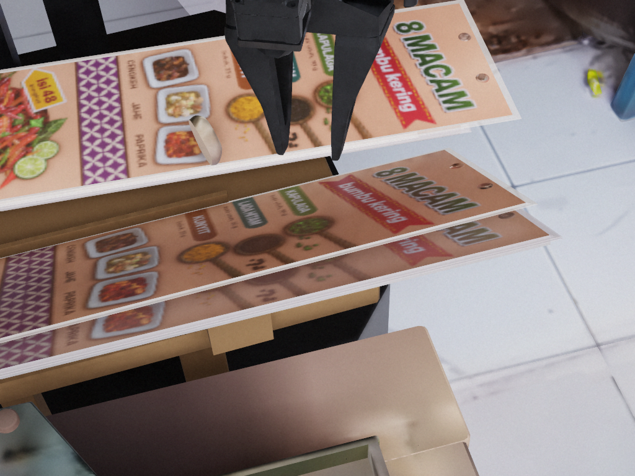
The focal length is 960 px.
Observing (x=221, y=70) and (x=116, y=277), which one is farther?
(x=221, y=70)

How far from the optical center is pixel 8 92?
2.181ft

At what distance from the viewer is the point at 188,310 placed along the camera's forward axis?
477 mm

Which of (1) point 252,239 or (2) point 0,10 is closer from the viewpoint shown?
(1) point 252,239

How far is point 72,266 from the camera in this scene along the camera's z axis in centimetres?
54.4

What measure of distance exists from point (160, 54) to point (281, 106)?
238 millimetres

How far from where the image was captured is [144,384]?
3.249 feet

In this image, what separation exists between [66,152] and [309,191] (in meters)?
0.16

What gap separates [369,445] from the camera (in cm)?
45.8

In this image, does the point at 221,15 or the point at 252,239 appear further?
the point at 221,15

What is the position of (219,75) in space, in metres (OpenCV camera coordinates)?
(-0.069, -0.113, 0.668)

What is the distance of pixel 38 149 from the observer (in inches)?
24.72

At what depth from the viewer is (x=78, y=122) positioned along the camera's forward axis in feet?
2.11

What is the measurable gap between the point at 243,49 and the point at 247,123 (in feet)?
0.64

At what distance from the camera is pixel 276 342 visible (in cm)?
101.8

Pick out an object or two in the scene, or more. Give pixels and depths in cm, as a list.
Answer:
- pale rounded wedge (213, 148): 59.2 cm

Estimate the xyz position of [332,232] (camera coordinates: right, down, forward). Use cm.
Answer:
(0.8, -0.3, 52.1)

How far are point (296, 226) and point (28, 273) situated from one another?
0.16 m
